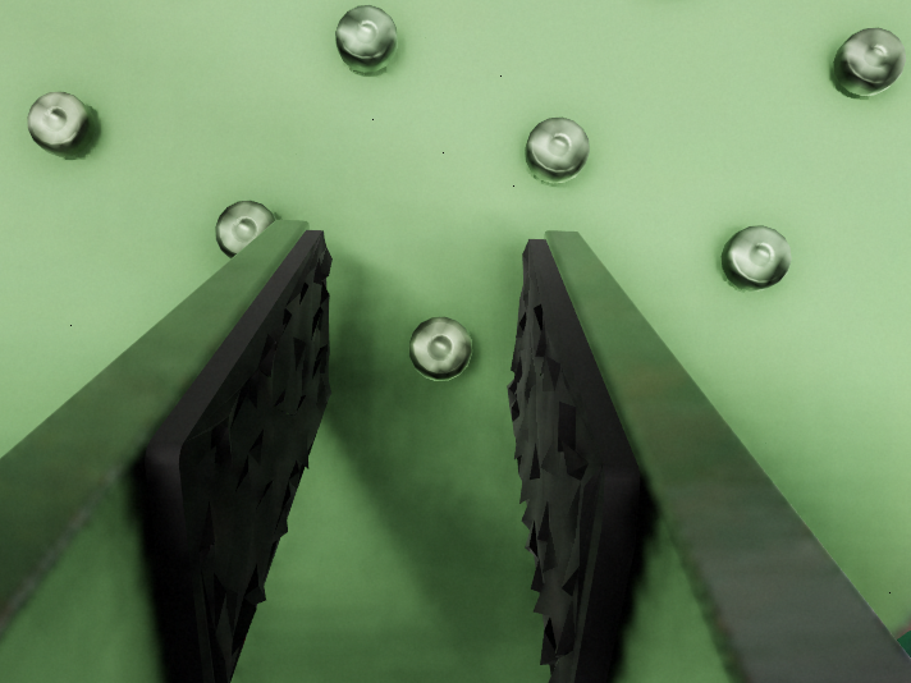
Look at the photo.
Operator: Find the offset of the small round metallic knob @ x=440, y=337 from the fingertip point, expressed in the gripper frame. Report lengths in inches.
Robot: right by 0.1 inches, down by 0.2 inches and forward by 0.3 inches
Operator: From where the fingers are now, what move reaches point x=36, y=119? Give all three directions. Report lengths in inches.
Robot: left by 2.2 inches, up by 0.8 inches and forward by 0.8 inches
Operator: Ignoring left-right and up-down, how far ahead of the fingers along the tool axis is point x=897, y=422 (inches)?
Robot: about 0.3 inches
Operator: Which side of the fingers is point x=897, y=422 on, and how far over (inches)?
Robot: right by 2.6 inches
